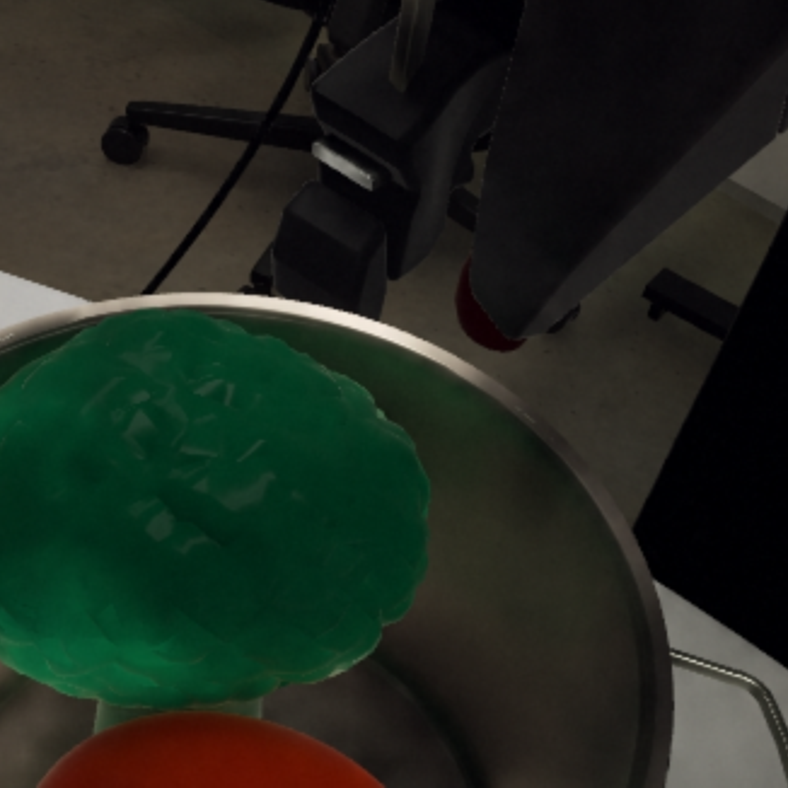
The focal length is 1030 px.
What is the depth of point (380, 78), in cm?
19.8
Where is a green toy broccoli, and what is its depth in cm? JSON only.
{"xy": [250, 559], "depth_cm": 10.5}
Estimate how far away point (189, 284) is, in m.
1.33
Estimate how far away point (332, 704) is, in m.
0.17
